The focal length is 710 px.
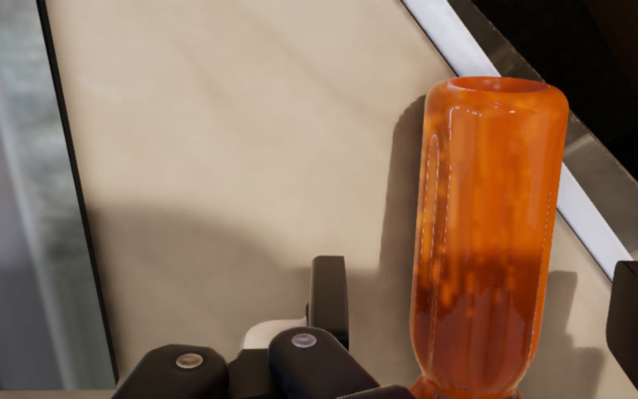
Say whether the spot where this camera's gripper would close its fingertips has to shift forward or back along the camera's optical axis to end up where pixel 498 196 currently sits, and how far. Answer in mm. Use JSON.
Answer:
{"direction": "back", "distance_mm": 25}

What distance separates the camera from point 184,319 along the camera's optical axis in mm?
194

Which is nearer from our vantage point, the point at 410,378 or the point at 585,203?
the point at 585,203

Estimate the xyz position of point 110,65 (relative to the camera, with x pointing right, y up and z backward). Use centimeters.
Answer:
(-4.8, 3.1, -16.3)

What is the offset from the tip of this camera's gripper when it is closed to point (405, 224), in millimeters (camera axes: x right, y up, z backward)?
(-14, 14, -12)

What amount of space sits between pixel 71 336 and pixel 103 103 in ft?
0.218

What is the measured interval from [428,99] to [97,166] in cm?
8.2

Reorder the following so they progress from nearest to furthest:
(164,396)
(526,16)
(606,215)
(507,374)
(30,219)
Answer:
(164,396), (507,374), (30,219), (606,215), (526,16)

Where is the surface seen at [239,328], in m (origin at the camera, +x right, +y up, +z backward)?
(-0.022, -0.035, -0.195)

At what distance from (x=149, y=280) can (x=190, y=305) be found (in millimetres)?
13

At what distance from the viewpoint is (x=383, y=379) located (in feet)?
0.661

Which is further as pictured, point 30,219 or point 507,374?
point 30,219

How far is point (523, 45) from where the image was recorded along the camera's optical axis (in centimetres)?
85.7

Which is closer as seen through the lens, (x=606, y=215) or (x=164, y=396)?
(x=164, y=396)

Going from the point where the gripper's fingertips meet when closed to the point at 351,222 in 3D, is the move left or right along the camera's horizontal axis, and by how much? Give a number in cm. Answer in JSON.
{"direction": "left", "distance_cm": 2.8}

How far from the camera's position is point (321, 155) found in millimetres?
172

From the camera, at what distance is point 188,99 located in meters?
0.167

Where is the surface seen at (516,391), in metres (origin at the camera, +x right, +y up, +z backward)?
(0.047, -0.045, -0.168)

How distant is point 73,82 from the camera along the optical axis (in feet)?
0.543

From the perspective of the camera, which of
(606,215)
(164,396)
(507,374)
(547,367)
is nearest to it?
(164,396)

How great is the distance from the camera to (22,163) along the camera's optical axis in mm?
170

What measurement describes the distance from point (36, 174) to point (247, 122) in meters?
0.052

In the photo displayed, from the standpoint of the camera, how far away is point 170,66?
16.3cm

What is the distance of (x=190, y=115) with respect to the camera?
0.168 m

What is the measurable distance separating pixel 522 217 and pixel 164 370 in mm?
76

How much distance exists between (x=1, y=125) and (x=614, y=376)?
0.567 feet

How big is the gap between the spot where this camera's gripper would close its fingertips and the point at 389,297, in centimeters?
2.8
